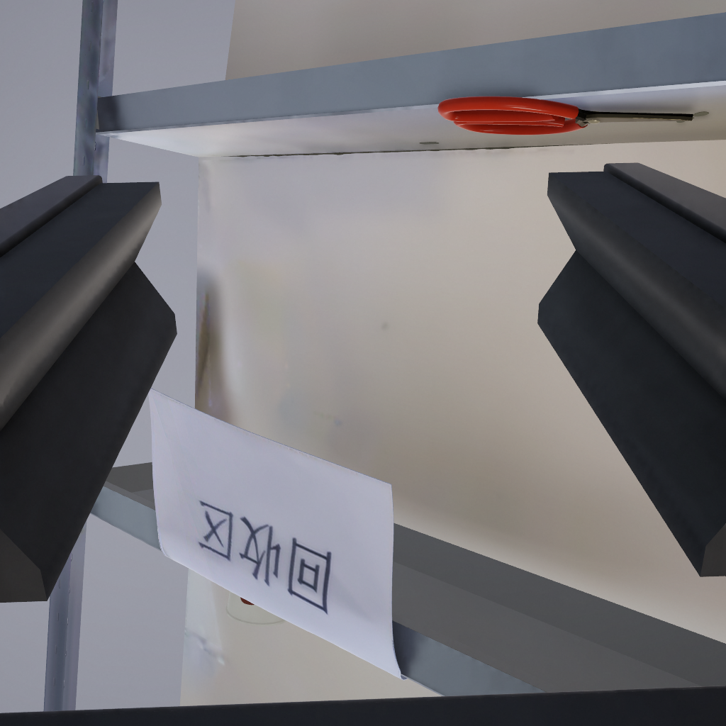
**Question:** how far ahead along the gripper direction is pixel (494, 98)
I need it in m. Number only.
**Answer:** 0.413

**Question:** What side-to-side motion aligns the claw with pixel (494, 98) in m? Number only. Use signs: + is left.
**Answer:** -0.096

